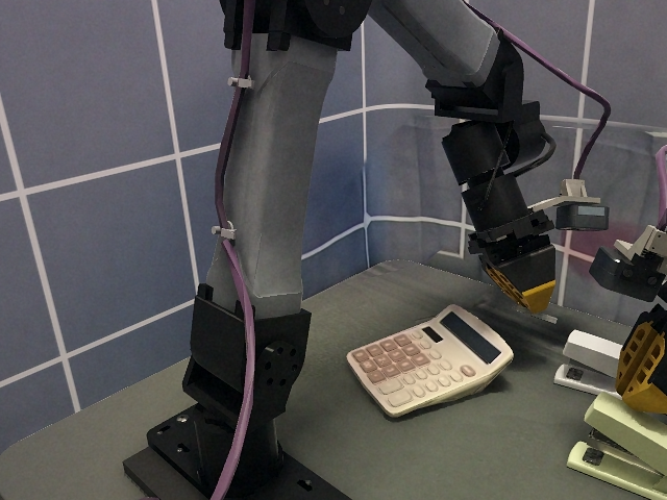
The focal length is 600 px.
Q: Estimate the camera's range to the spot at [491, 493]. In mm, please.
A: 477 millimetres
Q: So how far away from us is the light green stapler at [633, 457] in this picture (mm)?
A: 468 millimetres
Q: Looking at this photo, is the spot at [565, 435] or the spot at [497, 308] farther from where the picture was taken?
A: The spot at [497, 308]
Q: If I'm looking through this camera, how far away is the pink calculator at [449, 371] (mm)?
A: 601 millimetres
Q: I'd like to know the distance between the pink calculator at [449, 371] and the light green stapler at [633, 457]. In mm, please.
A: 182 millimetres
Q: From the camera, how far is the spot at [609, 250] (mm)?
A: 464 millimetres
